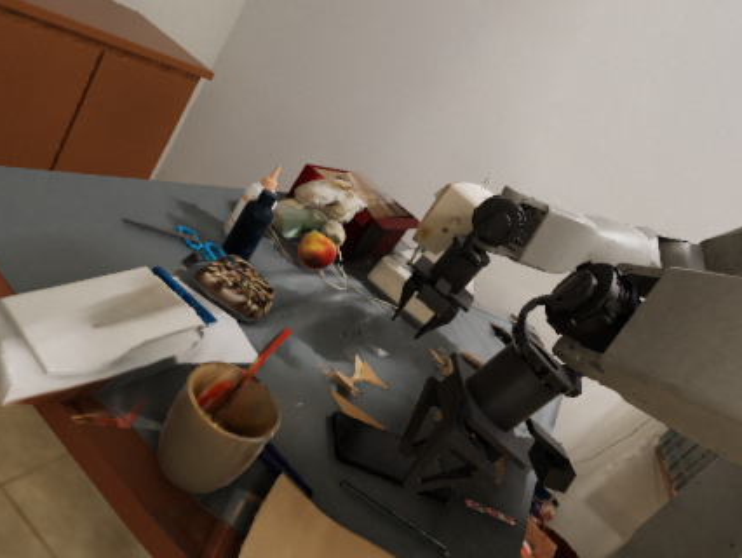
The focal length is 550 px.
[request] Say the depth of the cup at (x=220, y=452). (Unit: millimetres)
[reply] About 440 mm
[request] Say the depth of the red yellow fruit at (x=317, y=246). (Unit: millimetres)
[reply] About 1001 mm
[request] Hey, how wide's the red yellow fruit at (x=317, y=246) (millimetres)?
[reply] About 69 mm
